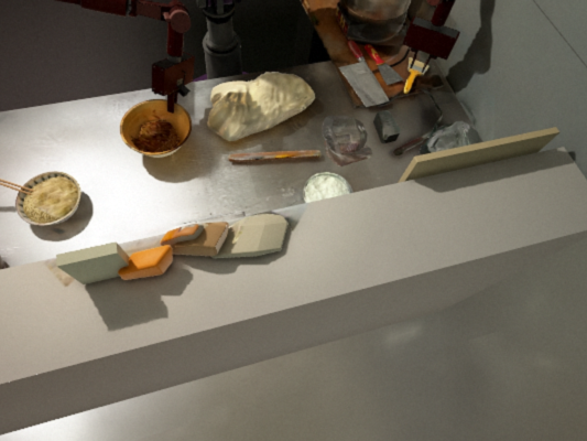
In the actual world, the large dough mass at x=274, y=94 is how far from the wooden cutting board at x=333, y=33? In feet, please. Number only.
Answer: 1.6
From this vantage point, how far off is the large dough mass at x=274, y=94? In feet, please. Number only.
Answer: 4.3
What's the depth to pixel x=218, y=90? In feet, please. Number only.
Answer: 4.4
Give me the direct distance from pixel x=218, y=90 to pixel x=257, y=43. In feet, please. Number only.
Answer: 5.0
